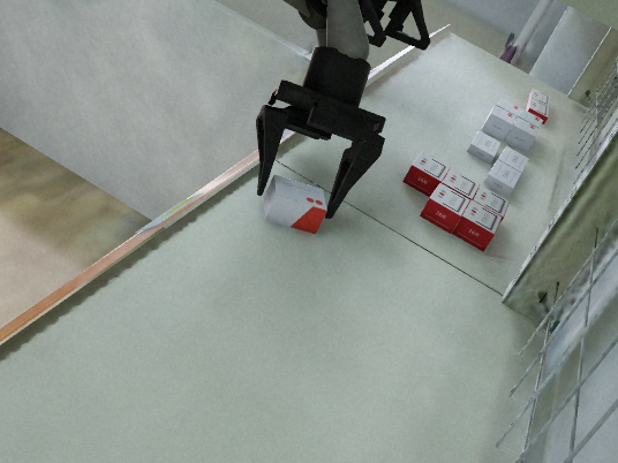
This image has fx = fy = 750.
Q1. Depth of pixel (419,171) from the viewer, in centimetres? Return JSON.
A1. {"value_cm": 86.1}

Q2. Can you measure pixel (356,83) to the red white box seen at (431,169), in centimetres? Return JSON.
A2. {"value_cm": 22.1}

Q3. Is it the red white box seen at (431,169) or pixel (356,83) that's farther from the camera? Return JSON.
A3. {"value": "red white box seen at (431,169)"}

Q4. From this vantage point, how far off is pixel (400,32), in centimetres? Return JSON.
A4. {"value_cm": 101.3}

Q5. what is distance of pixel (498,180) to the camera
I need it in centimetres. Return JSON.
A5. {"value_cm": 96.1}

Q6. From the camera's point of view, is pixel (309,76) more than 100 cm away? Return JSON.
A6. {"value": false}

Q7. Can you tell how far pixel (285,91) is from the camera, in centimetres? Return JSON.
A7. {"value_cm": 68.1}

